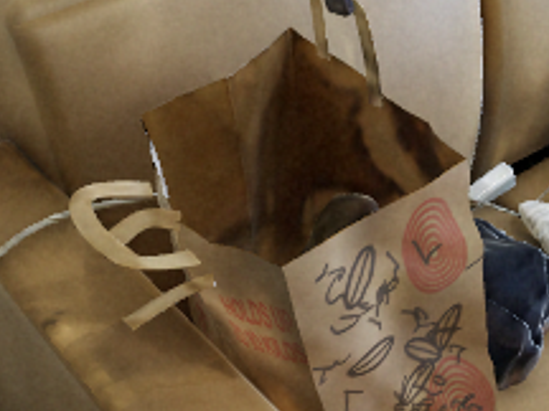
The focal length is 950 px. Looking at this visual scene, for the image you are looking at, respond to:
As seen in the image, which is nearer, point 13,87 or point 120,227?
point 120,227

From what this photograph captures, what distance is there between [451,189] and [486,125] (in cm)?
61.8

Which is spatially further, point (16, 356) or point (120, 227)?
point (16, 356)

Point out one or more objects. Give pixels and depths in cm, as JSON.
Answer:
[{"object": "brown paper bag", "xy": [402, 318], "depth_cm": 75.0}]

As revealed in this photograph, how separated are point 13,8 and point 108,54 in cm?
9.4

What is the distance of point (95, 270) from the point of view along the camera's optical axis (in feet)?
2.728

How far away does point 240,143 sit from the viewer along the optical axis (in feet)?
2.814

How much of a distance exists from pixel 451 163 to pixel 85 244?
339mm

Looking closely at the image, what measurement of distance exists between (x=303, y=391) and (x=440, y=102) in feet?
1.733

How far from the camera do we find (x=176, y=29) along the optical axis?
0.912 m

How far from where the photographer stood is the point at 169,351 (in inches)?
30.06

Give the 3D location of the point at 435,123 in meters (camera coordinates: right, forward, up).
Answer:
(0.199, 1.169, 0.102)

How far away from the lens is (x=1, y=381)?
41.49 inches

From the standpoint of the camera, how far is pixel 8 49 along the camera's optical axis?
2.847 feet

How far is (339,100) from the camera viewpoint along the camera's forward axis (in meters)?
0.883

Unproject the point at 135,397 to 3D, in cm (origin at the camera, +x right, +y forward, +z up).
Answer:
(-10.6, 73.0, -14.7)

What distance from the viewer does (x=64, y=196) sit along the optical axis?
90.8 centimetres
